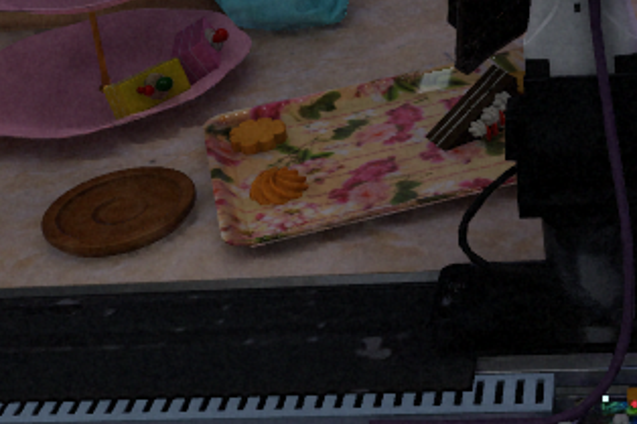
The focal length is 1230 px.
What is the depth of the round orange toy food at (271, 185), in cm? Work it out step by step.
Real span ~ 4.1 cm
Edges: (252, 185), (308, 185)
Span in the image = 308 - 252 = 56 px
Depth = focal length * real span / span in the image = 1230 * 4.1 / 56 = 90.1 cm
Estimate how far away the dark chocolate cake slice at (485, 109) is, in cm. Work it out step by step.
Real span ~ 7.6 cm
Edges: (448, 149), (516, 77)
Span in the image = sqrt((516 - 448)**2 + (149 - 77)**2) = 99 px
Depth = focal length * real span / span in the image = 1230 * 7.6 / 99 = 94.4 cm
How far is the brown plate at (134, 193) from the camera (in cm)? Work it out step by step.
Real span ~ 10.9 cm
Edges: (44, 237), (194, 187)
Span in the image = sqrt((194 - 44)**2 + (237 - 187)**2) = 158 px
Depth = focal length * real span / span in the image = 1230 * 10.9 / 158 = 84.9 cm
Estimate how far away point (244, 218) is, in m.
0.873
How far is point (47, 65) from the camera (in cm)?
116.3
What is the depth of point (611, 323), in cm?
69.5
